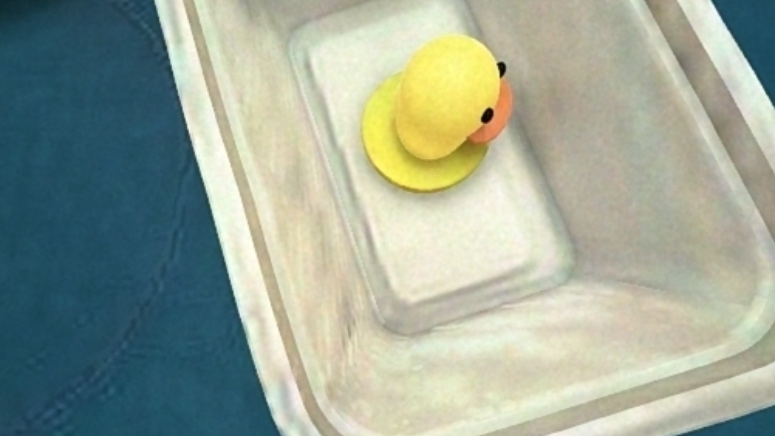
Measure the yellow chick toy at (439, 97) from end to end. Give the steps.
Real size ≈ 3.6 cm
Edge pixels: (394, 106), (507, 84)
Size in the image = √((507 − 394)² + (106 − 84)²) = 115 px
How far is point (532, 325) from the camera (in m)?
0.101
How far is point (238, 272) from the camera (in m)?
0.074
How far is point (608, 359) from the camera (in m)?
0.077
